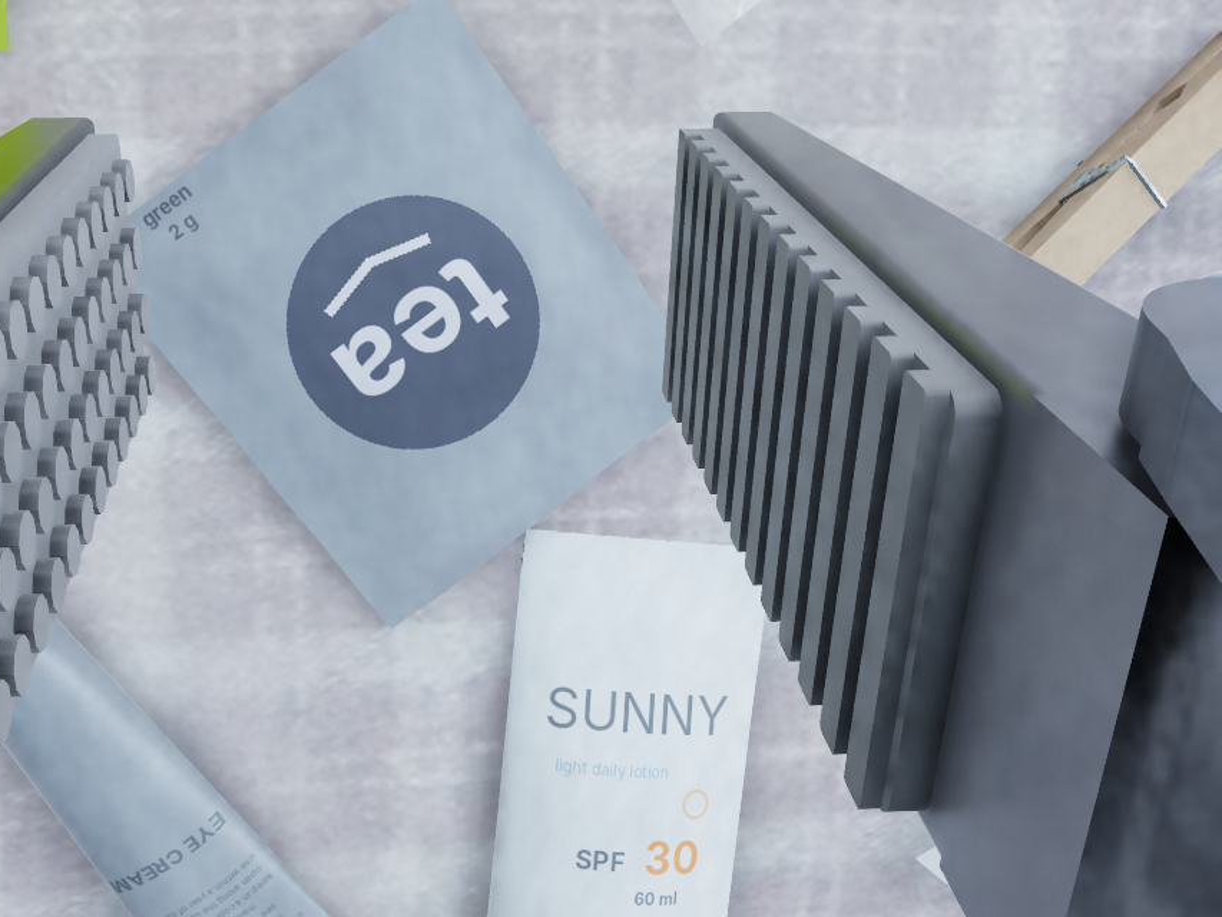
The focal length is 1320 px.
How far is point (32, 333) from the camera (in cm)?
7.5
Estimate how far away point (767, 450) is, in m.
0.078
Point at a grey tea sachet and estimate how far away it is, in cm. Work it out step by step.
Pixel: (466, 303)
Opposite edges: (259, 117), (552, 510)
Span in pixels = sqrt((552 - 259)^2 + (510 - 117)^2) = 490 px
Actual span ≈ 7.7 cm
Distance from the camera = focal length * actual span / span in pixels = 1320 * 7.7 / 490 = 20.7 cm
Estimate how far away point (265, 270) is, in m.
0.198
